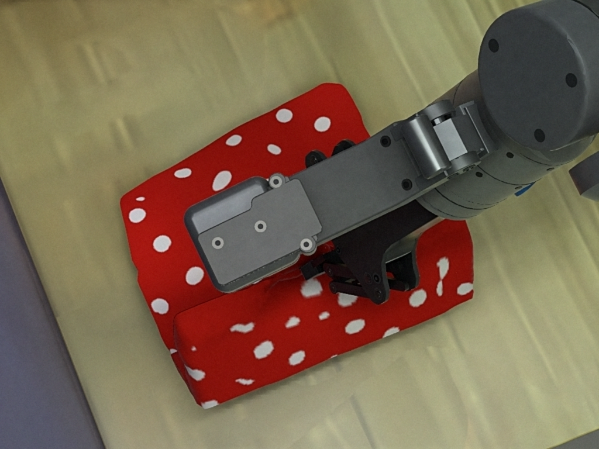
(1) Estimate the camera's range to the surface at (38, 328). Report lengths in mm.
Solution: 773 mm
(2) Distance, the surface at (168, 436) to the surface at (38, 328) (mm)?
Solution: 119 mm
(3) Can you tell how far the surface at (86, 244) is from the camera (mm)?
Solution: 850 mm
